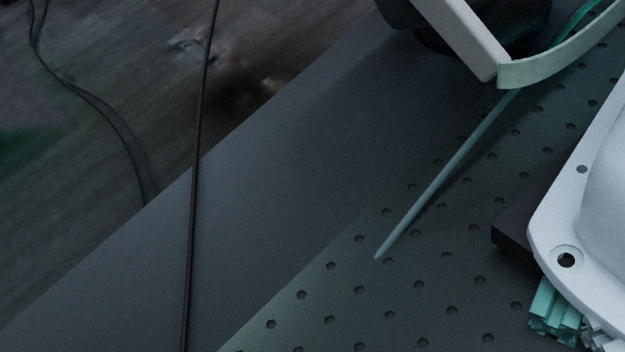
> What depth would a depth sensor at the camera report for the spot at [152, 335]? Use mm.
391 mm from the camera.
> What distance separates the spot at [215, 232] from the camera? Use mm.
Close to 427 mm.
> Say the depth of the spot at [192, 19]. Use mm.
About 1895 mm from the camera.
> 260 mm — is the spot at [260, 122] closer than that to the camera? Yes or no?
No
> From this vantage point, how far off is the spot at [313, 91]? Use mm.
I'd estimate 488 mm.
